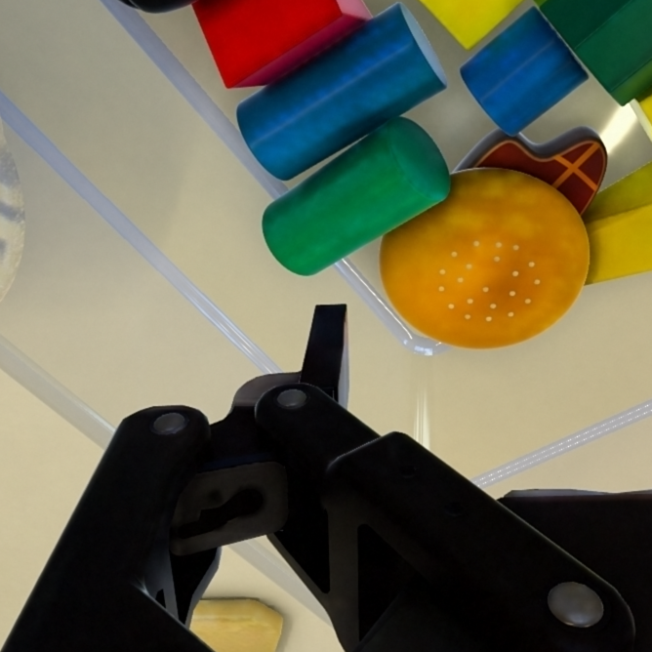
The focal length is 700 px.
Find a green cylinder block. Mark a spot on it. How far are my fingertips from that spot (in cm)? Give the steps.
Where the fingertips would meet: at (515, 318), depth ≈ 17.2 cm
Green cylinder block: at (364, 192), depth ≈ 21.1 cm
Forward = object depth - fingertip depth = 21.1 - 17.2 = 3.9 cm
Right of the fingertips ≈ -3.9 cm
Down from the fingertips ≈ -3.3 cm
Distance = sqrt(forward^2 + right^2 + down^2) = sqrt(3.9^2 + (-3.9)^2 + (-3.3)^2) = 6.4 cm
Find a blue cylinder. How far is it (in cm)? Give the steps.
Position in the image: (271, 126)
Edge pixels: (248, 149), (428, 41)
Size in pixels = sqrt((428 - 248)^2 + (149 - 41)^2) = 210 px
Physical size ≈ 6.3 cm
Depth = focal length * physical size / size in pixels = 700 * 6.3 / 210 = 21.0 cm
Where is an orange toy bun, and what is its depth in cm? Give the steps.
Position in the image: (524, 282)
Edge pixels: (415, 328), (562, 194)
Size in pixels = sqrt((562 - 415)^2 + (328 - 194)^2) = 199 px
Physical size ≈ 7.0 cm
Depth = focal length * physical size / size in pixels = 700 * 7.0 / 199 = 24.6 cm
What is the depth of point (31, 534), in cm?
36.2
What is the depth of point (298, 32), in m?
0.19
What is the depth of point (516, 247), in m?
0.23
